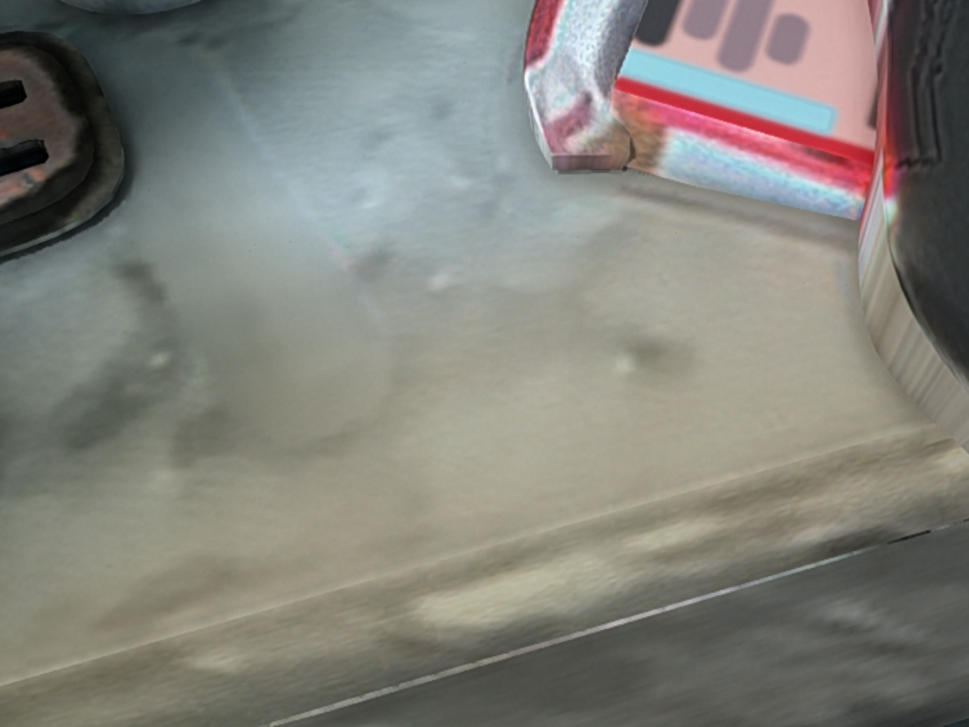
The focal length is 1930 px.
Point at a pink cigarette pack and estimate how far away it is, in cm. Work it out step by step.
Location: (708, 68)
Edges: (531, 8), (875, 65)
Size in the image = sqrt((875 - 531)^2 + (65 - 8)^2) = 349 px
True size ≈ 4.9 cm
Distance = focal length * true size / size in the image = 1930 * 4.9 / 349 = 27.1 cm
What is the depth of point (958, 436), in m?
0.24
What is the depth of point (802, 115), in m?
0.26
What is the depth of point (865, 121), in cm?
25.8
